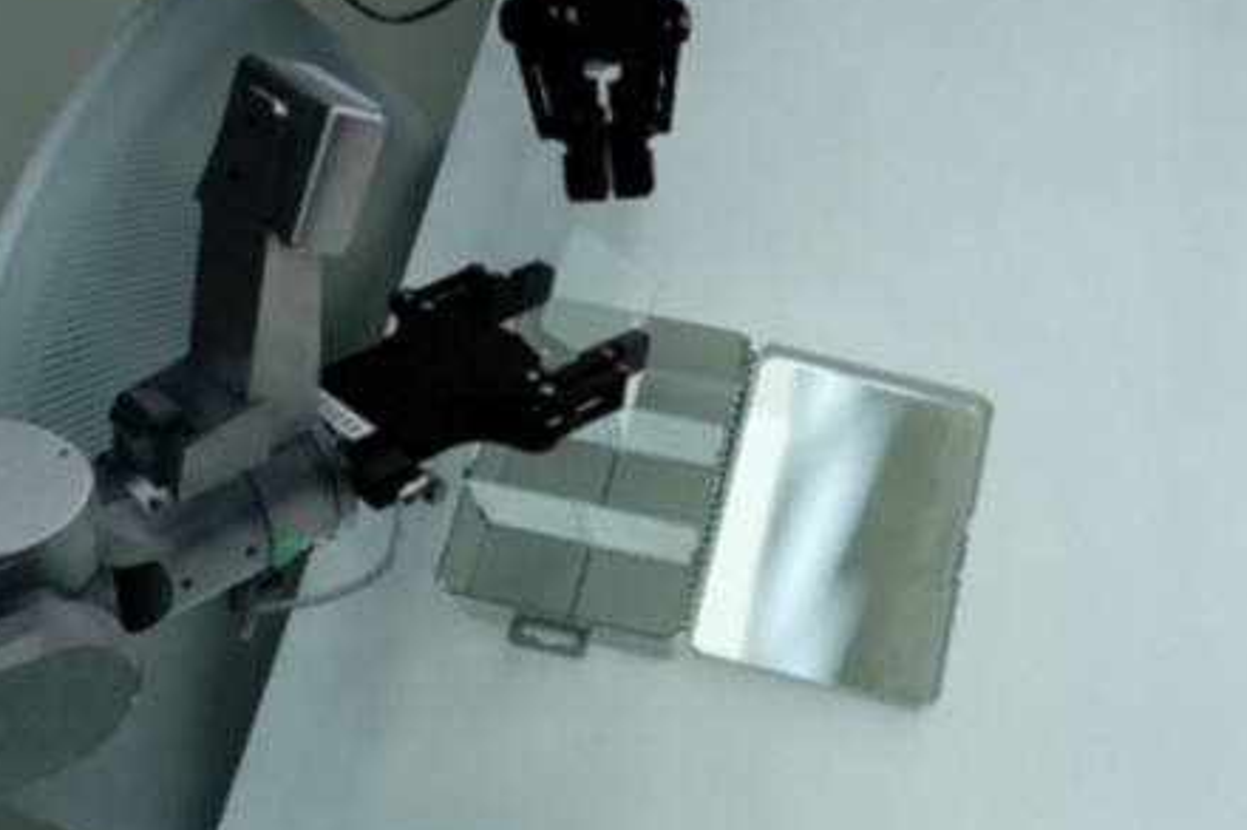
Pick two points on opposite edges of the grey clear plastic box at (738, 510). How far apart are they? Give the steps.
True span ≈ 24.4 cm
Opposite edges: (465, 458), (966, 554)
Span in pixels = √((966 - 465)² + (554 - 458)²) = 510 px
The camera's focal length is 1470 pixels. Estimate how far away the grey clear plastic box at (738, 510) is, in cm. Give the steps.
Distance = focal length · true span / span in pixels = 1470 · 24.4 / 510 = 70.3 cm
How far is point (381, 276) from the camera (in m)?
0.833
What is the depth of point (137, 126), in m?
0.678
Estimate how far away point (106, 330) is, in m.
0.685
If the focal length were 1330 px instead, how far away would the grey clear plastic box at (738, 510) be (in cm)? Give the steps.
Distance = focal length · true span / span in pixels = 1330 · 24.4 / 510 = 63.6 cm
